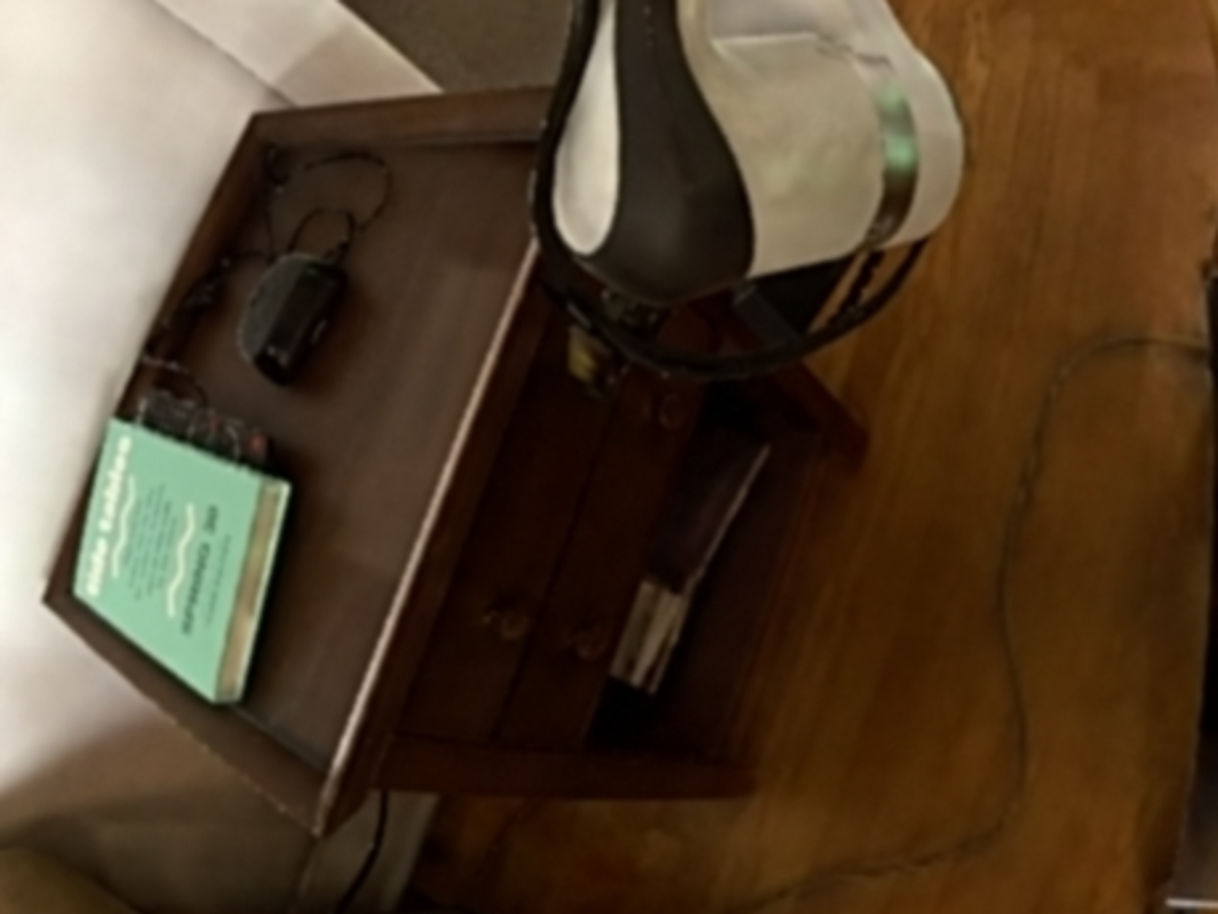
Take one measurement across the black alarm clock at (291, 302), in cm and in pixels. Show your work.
Physical span ≈ 9.3 cm
Edges: (256, 367), (316, 259)
Apparent span = √((316 - 256)² + (367 - 259)²) = 124 px
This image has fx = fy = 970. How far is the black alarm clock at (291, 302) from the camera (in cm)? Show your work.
Distance from the camera = focal length × physical span / apparent span = 970 × 9.3 / 124 = 72.8 cm
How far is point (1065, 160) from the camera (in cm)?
109.9
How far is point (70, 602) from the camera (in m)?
0.76
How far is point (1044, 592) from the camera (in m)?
0.92
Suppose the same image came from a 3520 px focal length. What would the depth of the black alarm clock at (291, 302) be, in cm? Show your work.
Distance from the camera = focal length × physical span / apparent span = 3520 × 9.3 / 124 = 264.0 cm
